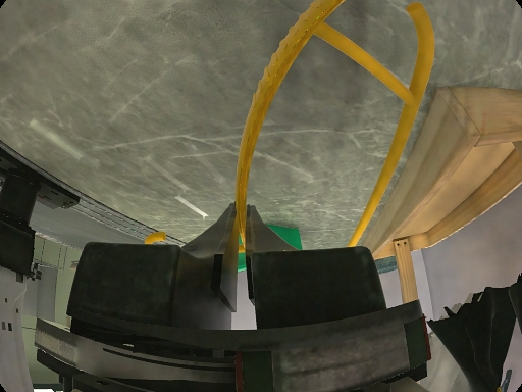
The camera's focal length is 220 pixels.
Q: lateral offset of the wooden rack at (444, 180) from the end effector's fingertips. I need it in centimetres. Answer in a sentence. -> The left/right gap between the gripper fingers and the wooden rack at (444, 180) measures 18.3 centimetres to the right.
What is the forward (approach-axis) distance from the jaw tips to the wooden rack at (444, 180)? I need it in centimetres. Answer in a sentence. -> Ignoring sideways offset, the wooden rack at (444, 180) is ahead of the fingertips along the gripper's axis by 1.7 centimetres.
